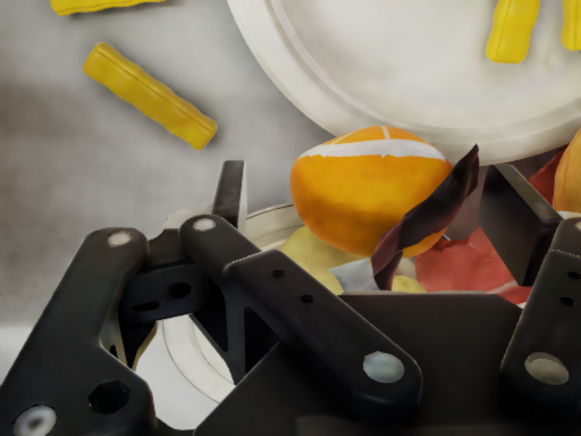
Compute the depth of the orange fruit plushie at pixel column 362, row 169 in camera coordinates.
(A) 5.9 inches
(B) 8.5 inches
A
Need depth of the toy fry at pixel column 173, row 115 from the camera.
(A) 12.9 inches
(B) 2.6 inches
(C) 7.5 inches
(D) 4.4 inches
C
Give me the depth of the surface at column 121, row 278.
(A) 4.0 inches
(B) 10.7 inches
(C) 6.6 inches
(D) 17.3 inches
A
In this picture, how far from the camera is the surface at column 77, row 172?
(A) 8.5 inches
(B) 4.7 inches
A
